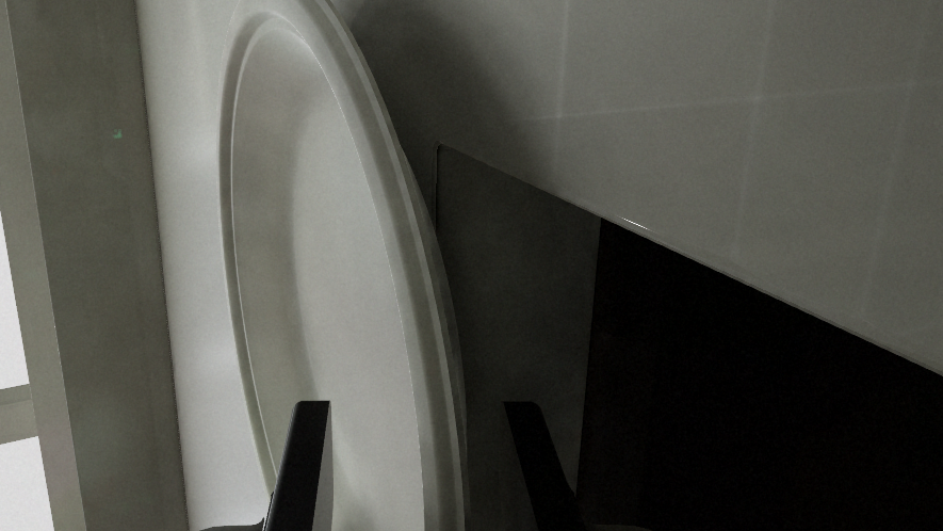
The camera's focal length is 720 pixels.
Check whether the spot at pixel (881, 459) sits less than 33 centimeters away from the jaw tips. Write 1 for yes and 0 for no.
1

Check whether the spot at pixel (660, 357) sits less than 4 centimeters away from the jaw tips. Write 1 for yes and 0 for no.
0

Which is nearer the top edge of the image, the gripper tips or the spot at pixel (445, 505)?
the gripper tips

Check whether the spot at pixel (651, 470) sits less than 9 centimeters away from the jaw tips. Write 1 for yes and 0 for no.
1

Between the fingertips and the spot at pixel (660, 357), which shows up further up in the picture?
the spot at pixel (660, 357)

